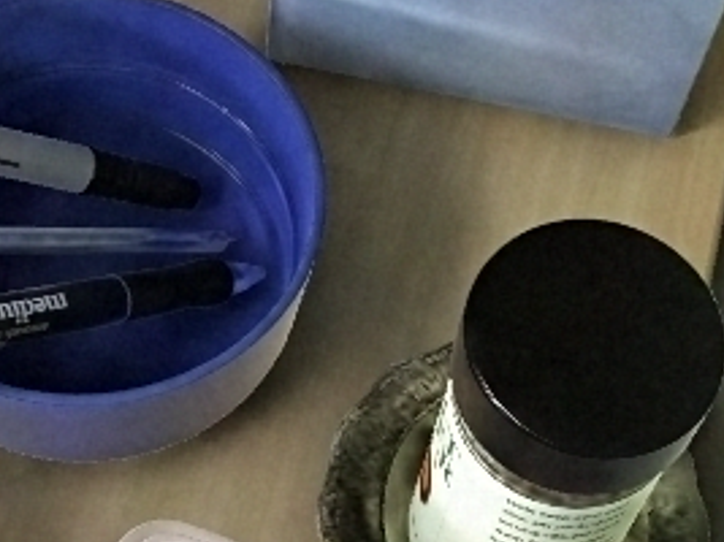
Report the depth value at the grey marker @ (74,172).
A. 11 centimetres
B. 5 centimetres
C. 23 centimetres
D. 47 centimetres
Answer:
D. 47 centimetres
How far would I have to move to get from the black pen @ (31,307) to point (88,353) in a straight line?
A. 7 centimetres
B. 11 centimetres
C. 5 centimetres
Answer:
C. 5 centimetres
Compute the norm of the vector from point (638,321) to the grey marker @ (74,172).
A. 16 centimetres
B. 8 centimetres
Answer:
A. 16 centimetres
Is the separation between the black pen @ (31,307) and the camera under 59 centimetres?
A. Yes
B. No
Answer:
A. Yes
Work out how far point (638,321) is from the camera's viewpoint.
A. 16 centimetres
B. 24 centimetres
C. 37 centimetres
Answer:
C. 37 centimetres
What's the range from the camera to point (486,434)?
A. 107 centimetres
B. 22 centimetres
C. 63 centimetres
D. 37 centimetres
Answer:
D. 37 centimetres
